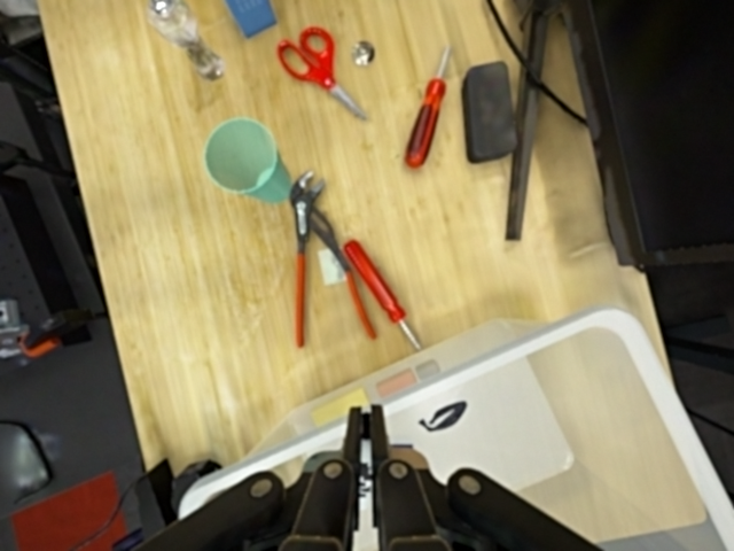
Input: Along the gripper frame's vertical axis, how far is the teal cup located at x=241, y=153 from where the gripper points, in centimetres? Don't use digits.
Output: Twenty-three centimetres up
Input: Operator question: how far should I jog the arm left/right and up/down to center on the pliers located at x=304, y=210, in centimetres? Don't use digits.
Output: Eight centimetres left / seventeen centimetres up
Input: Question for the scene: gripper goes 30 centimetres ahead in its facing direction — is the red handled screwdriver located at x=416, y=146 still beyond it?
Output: No
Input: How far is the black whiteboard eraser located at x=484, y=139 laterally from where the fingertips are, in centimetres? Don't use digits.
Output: Fifteen centimetres right
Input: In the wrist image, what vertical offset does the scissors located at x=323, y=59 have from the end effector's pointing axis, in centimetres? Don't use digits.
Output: Thirty-eight centimetres up
